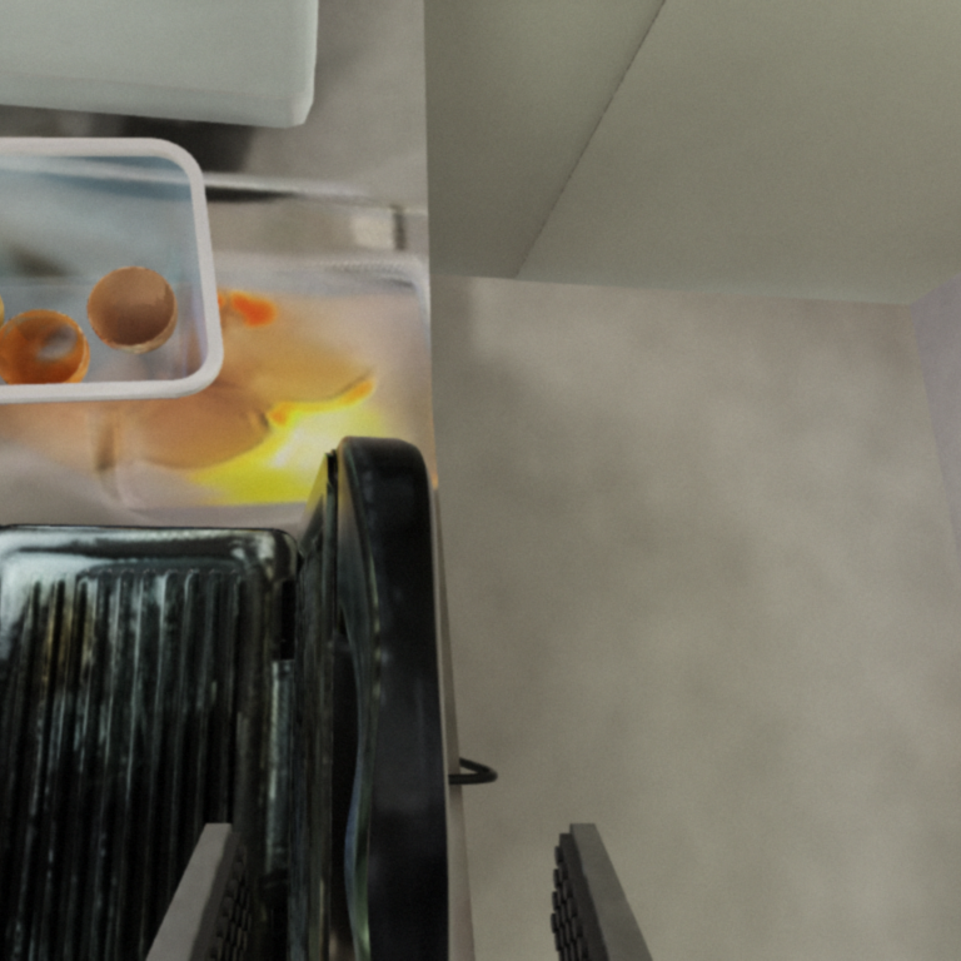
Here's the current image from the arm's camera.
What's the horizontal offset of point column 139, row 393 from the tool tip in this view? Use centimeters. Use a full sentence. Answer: With respect to the gripper tips, the lateral displacement of point column 139, row 393 is 11.2 centimeters to the left.
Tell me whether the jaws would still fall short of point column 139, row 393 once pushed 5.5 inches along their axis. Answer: Yes
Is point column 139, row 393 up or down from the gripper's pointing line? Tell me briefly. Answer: The gripper should go up.
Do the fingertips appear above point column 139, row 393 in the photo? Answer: No.
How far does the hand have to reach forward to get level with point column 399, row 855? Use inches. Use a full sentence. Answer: The along-axis distance from the fingertips to point column 399, row 855 works out to 0.3 inches.
